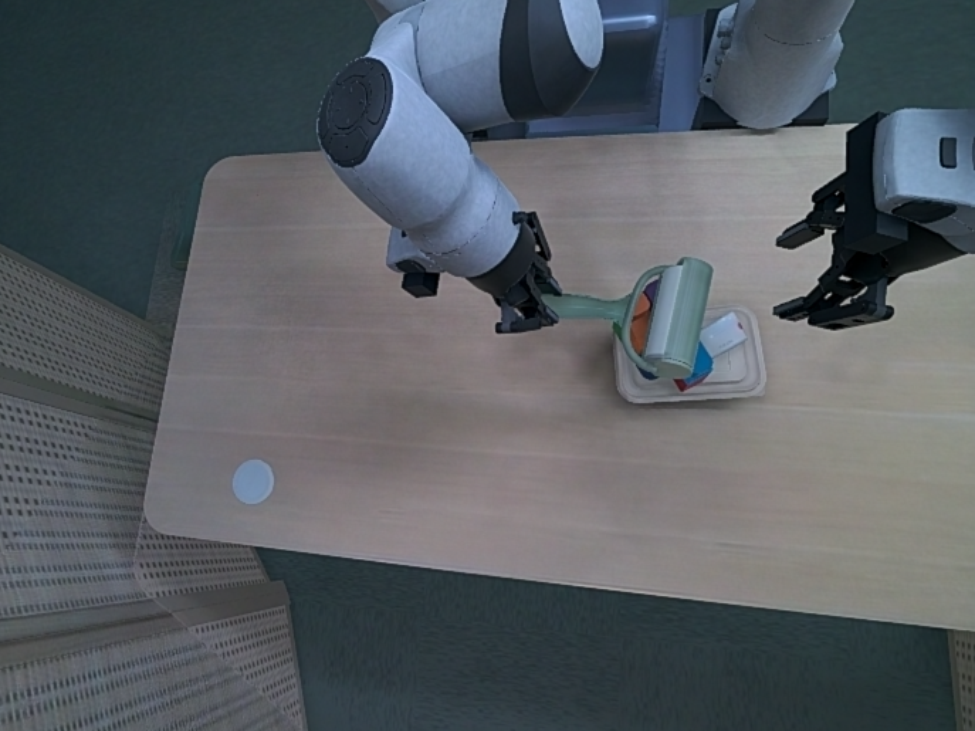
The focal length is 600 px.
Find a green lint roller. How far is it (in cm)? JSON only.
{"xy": [683, 312], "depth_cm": 59.7}
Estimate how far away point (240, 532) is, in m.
0.939
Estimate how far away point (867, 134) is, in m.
0.417
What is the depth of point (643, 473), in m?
0.832
